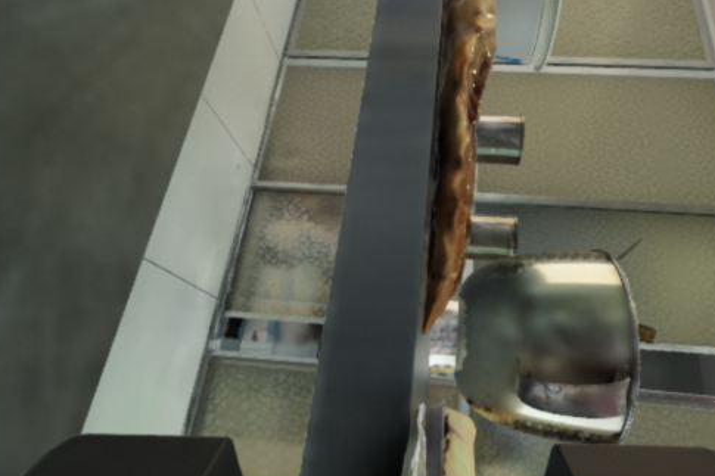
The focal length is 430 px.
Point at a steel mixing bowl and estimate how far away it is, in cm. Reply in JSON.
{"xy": [507, 324], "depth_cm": 42.5}
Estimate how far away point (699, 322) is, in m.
1.613
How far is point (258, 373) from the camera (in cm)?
157.6
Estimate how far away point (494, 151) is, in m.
0.566
